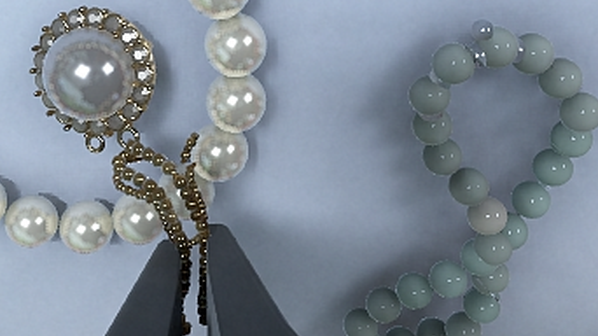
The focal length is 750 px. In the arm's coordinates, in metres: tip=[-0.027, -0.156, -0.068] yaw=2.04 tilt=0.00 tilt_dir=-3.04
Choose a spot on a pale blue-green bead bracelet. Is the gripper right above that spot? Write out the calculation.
Pale blue-green bead bracelet: pixel (436, 133)
Spot straight below the gripper: (194, 209)
Gap right in the picture ≈ 0.038 m
Gap up in the picture ≈ 0.019 m
Picture right, in the arm's axes = (cos(yaw), sin(yaw)) = (cos(2.04), sin(2.04)) = (-0.452, 0.892)
Picture up, in the arm's axes = (-sin(yaw), cos(yaw)) = (-0.892, -0.452)
Move = gap right × picture right + gap up × picture up = 0.038 × (-0.452, 0.892) + 0.019 × (-0.892, -0.452) = (-0.034, 0.025) m
Target = tip + move = (-0.027, -0.156) + (-0.034, 0.025) = (-0.061, -0.131) m
Length of the move = √((-0.034)² + 0.025²) = 0.042 m
Lined up (within 0.02 m)? 0.042 ≥ 0.02, so no
